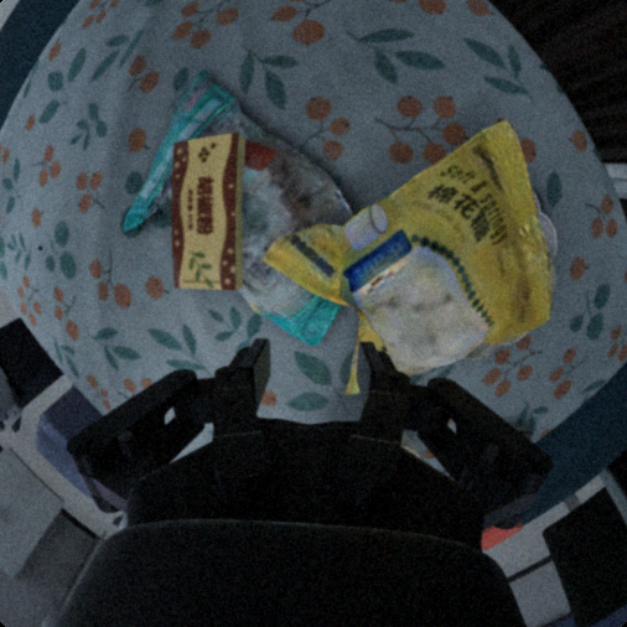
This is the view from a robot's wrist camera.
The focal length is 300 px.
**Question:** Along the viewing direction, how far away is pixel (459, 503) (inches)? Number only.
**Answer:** 2.1

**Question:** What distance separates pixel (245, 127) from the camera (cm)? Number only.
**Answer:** 21.1

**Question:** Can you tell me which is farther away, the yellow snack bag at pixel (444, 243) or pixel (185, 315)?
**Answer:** pixel (185, 315)

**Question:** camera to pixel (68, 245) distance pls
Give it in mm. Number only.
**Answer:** 276

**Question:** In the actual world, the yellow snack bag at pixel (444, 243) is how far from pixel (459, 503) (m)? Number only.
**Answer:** 0.175

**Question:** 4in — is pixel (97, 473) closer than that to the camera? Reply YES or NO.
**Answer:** YES.

